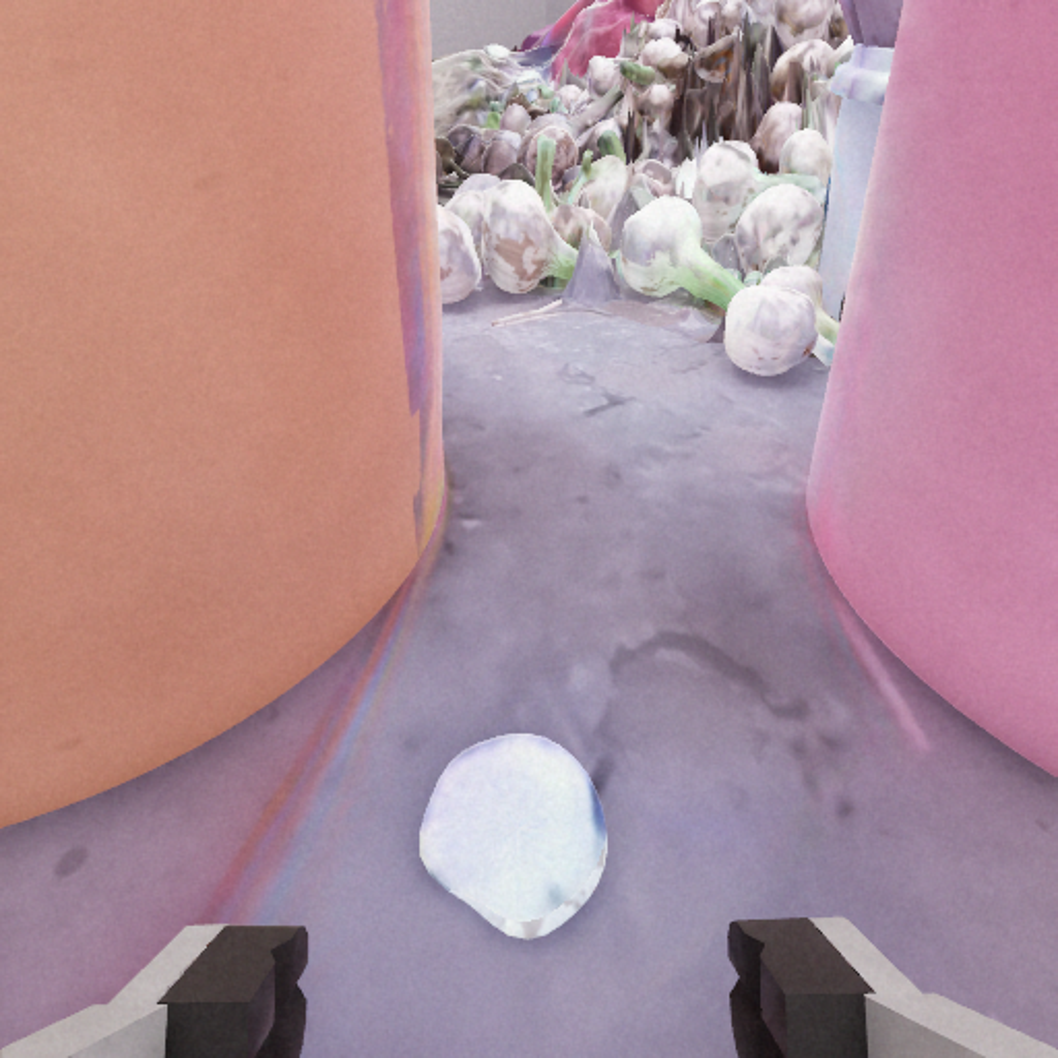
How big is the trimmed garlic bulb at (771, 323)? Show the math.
True size ≈ 4.4 cm
Edge pixels: (771, 287), (771, 375)
Apparent size = 375 - 287 = 88 px
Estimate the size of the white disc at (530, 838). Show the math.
True size ≈ 4.0 cm
Edge pixels: (444, 772), (594, 887)
Apparent size = √((594 - 444)² + (887 - 772)²) = 189 px
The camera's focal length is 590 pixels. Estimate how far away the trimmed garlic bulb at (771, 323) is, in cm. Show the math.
Distance from the camera = focal length × true size / apparent size = 590 × 4.4 / 88 = 29.5 cm
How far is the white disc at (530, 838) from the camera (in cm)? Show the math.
Distance from the camera = focal length × true size / apparent size = 590 × 4.0 / 189 = 12.5 cm
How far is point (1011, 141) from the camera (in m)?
0.104
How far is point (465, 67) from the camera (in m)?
1.003
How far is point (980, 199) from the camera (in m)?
0.113
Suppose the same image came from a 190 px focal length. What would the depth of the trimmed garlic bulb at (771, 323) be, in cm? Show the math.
Distance from the camera = focal length × true size / apparent size = 190 × 4.4 / 88 = 9.5 cm
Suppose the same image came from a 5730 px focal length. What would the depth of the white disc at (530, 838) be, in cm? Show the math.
Distance from the camera = focal length × true size / apparent size = 5730 × 4.0 / 189 = 121.3 cm
